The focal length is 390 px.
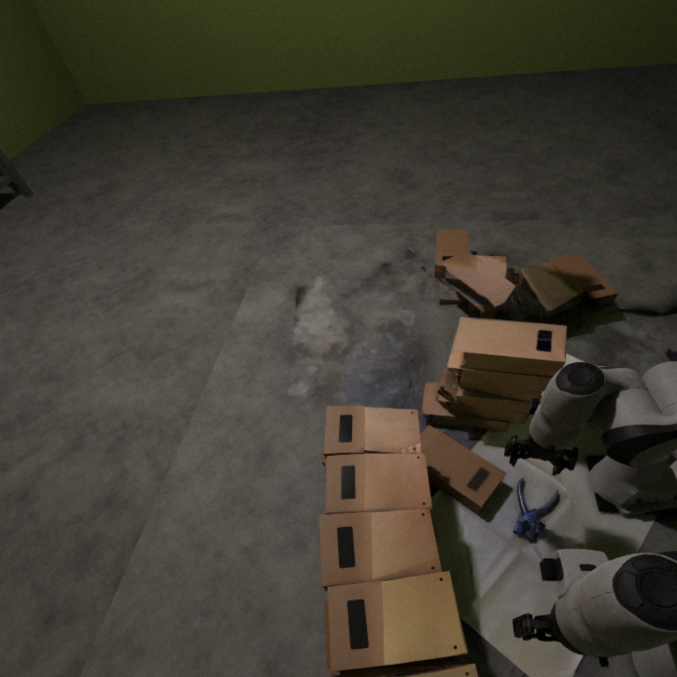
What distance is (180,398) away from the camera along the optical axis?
4.829 ft

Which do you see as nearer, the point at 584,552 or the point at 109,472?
the point at 584,552

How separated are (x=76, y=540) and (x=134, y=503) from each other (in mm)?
178

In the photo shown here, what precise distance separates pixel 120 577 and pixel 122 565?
0.033m

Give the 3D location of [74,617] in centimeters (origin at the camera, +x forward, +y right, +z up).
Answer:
(93.5, -69.0, -74.2)

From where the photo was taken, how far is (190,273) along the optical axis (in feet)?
6.847

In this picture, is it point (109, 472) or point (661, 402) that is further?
point (109, 472)

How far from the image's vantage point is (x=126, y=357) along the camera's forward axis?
5.524 feet

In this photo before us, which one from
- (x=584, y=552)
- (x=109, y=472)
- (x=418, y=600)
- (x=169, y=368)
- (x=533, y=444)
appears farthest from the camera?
(x=169, y=368)

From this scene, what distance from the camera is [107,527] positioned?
3.672 feet

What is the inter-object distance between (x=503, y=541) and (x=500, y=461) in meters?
0.244

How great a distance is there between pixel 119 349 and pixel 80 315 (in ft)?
1.214

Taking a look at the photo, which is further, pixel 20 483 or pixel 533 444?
pixel 20 483

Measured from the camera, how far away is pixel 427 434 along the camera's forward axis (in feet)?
3.739

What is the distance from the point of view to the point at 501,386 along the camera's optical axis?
103.2 cm

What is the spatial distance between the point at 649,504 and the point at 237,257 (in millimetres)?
1970

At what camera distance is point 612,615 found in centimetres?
31.7

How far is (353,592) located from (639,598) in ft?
1.534

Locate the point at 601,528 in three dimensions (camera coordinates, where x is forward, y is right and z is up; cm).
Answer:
(90.5, 70.3, -51.3)

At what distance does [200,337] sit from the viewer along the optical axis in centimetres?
171.5

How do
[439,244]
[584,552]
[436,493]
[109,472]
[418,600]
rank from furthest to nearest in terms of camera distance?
1. [439,244]
2. [109,472]
3. [436,493]
4. [418,600]
5. [584,552]

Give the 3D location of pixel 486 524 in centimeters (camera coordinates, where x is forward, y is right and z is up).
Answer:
(95.8, 40.8, -52.1)

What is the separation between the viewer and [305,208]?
2425mm
